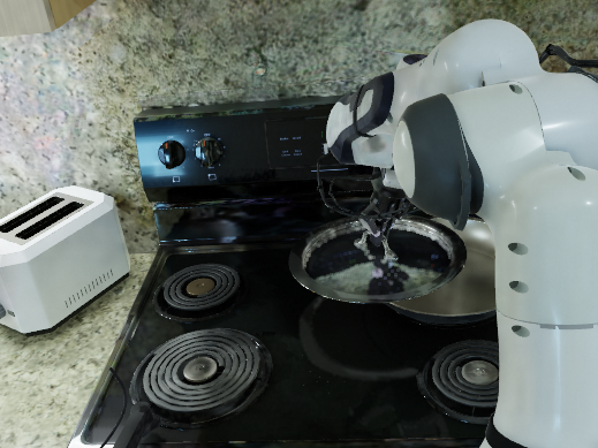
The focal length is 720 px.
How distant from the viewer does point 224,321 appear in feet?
4.237

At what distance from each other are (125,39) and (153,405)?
27.43 inches

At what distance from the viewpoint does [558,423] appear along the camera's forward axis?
53.1 centimetres

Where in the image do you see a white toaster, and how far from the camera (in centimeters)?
(14, 276), 132.3 centimeters

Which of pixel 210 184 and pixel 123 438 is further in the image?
pixel 210 184

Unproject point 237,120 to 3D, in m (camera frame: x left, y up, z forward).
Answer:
(0.117, 0.198, 1.378)

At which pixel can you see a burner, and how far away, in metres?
(167, 354), 1.207 metres

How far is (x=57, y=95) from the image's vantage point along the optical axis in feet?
4.790

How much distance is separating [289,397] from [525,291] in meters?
0.644

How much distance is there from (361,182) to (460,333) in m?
0.364

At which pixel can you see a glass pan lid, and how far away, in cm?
[395, 273], 121.3 cm

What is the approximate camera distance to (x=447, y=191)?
1.898 feet

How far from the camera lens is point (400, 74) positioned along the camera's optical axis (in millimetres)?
807

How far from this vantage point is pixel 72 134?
150.4 cm

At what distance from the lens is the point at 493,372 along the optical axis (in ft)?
3.558

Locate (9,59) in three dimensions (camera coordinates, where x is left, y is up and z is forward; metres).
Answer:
(0.570, 0.325, 1.429)

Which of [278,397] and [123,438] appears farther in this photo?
[278,397]

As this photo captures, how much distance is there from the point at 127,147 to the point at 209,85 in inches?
9.10

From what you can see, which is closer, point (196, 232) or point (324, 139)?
point (324, 139)

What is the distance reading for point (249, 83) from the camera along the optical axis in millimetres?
1413
